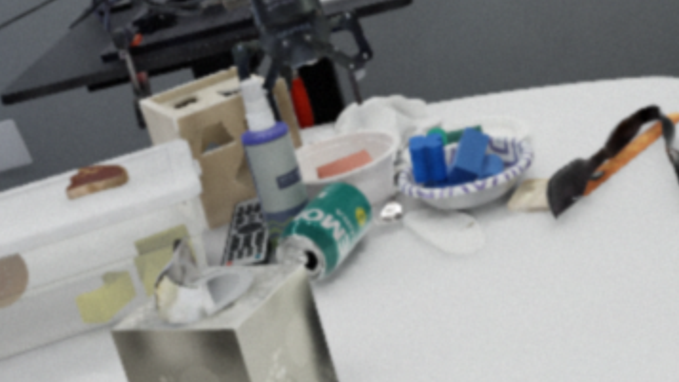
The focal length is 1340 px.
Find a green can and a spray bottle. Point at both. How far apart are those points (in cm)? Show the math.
Green can: at (341, 225), depth ≈ 134.5 cm
Spray bottle: at (286, 173), depth ≈ 138.5 cm
Gap in the image plane ≈ 7.8 cm
Depth gap = 138.5 − 134.5 = 4.0 cm
Total distance = √(gap in the image plane² + depth gap²) = √(7.8² + 4.0²) = 8.8 cm
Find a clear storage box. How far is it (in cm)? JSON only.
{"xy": [124, 278], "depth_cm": 134.4}
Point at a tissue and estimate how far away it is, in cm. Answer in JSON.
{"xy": [193, 301], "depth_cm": 99.1}
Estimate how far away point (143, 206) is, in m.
1.308
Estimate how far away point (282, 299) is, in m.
1.011
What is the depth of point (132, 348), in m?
1.005
